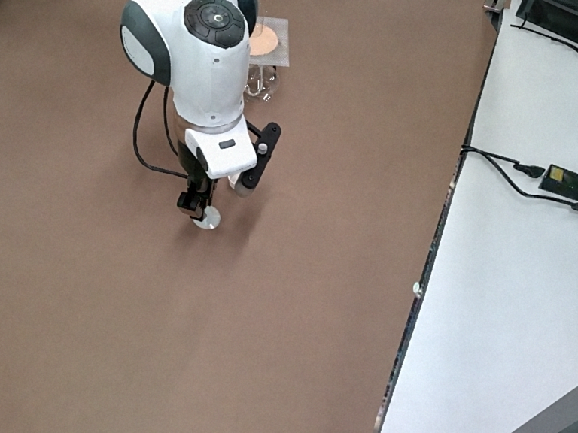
### What's the distance to the point at x=49, y=118 from the camera position? Tell me briefly.
The camera is 1.073 meters from the point at x=49, y=118.

### How far is the point at x=49, y=118 away from the point at x=345, y=327? Tell me briefly.
Approximately 0.611 meters.

### What is the Euclidean distance between the point at x=349, y=238 and the point at x=150, y=361? Tell me briefly.
Close to 0.362 meters.

### Can you tell how far the point at x=98, y=149 is from the camera? Tell me briefly.
The depth is 1.047 meters.

